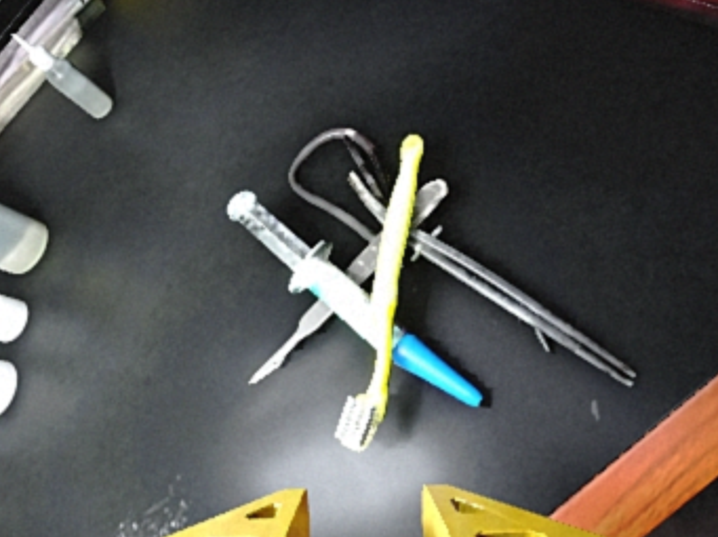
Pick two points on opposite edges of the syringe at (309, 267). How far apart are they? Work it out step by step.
Actual size ≈ 2.6 cm
Endpoints: (290, 283), (330, 251)
Size in the image = sqrt((330 - 290)^2 + (283 - 251)^2) = 51 px
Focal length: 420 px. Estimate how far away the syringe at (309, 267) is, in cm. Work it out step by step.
Distance from the camera = focal length * actual size / size in the image = 420 * 2.6 / 51 = 21.4 cm
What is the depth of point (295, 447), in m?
0.204
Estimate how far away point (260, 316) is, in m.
0.233
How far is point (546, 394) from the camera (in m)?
0.171
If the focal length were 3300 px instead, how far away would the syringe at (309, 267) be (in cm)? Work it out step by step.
Distance from the camera = focal length * actual size / size in the image = 3300 * 2.6 / 51 = 168.2 cm
